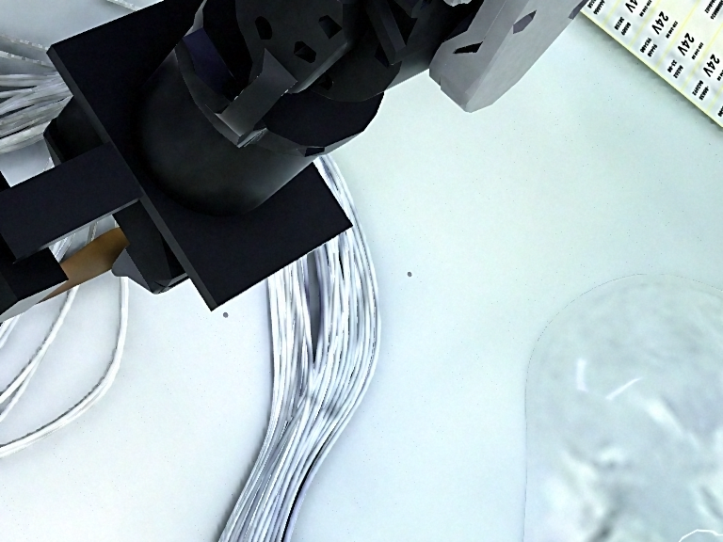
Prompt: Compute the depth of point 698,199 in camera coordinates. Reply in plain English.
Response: Roughly 70 cm from the viewpoint.

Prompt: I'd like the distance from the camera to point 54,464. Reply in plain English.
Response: Close to 50 cm.

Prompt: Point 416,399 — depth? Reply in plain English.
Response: 59 cm, roughly.

